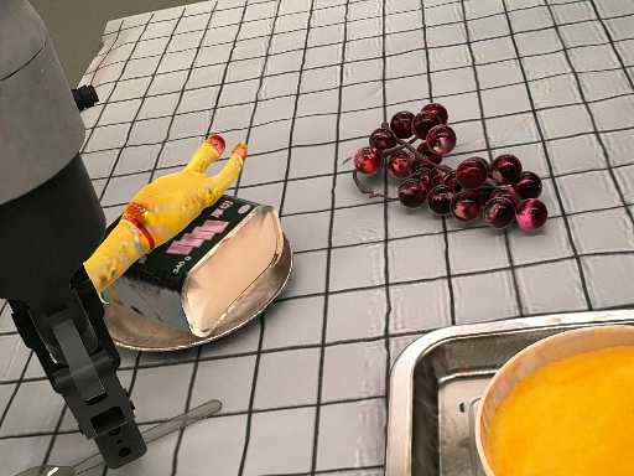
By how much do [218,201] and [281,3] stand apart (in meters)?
0.470

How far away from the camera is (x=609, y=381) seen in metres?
0.412

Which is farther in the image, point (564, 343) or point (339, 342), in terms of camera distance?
point (339, 342)

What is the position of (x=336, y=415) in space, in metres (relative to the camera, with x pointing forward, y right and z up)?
(0.496, 0.010, -0.094)

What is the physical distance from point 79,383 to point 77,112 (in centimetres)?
11.5

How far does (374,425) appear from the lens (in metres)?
0.484

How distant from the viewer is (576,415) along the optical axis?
1.318 ft

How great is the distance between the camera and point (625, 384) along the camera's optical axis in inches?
16.10

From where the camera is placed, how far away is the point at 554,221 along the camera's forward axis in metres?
0.593

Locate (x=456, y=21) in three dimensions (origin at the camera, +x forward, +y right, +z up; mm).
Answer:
(874, 130, 201)

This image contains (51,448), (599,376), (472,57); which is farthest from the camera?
(472,57)

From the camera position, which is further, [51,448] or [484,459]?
[51,448]

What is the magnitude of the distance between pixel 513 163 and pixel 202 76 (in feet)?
1.295

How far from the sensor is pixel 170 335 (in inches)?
22.79

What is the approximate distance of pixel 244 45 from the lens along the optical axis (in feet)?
3.073

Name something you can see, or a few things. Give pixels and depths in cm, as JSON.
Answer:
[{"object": "spoon", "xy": [212, 405], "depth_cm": 52.0}, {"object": "yellow rubber chicken", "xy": [161, 205], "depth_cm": 56.2}, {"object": "dark red grapes", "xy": [472, 193], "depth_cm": 60.2}]

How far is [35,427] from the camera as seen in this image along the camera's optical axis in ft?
1.769

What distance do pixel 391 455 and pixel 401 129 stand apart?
0.286 metres
